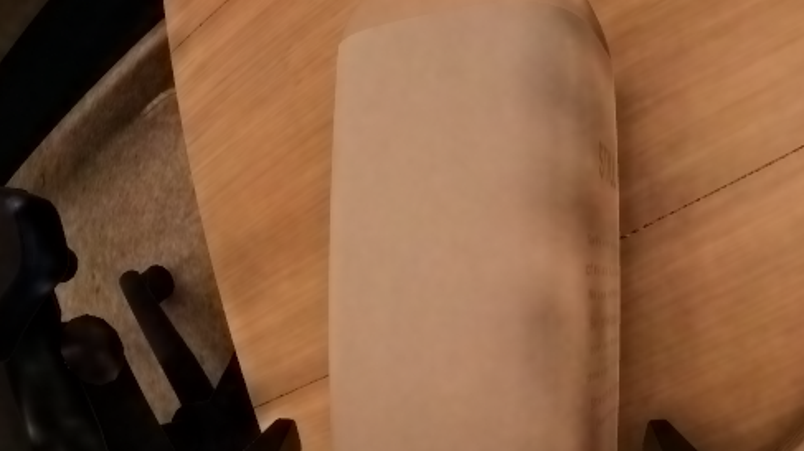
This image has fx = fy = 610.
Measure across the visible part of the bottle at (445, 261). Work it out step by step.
Physical size ≈ 6.0 cm
Endpoints: (328, 261), (618, 261)
Size in the image = 618 - 328 = 290 px
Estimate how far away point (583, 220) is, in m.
0.11
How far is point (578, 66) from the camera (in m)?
0.11
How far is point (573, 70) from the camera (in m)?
0.11
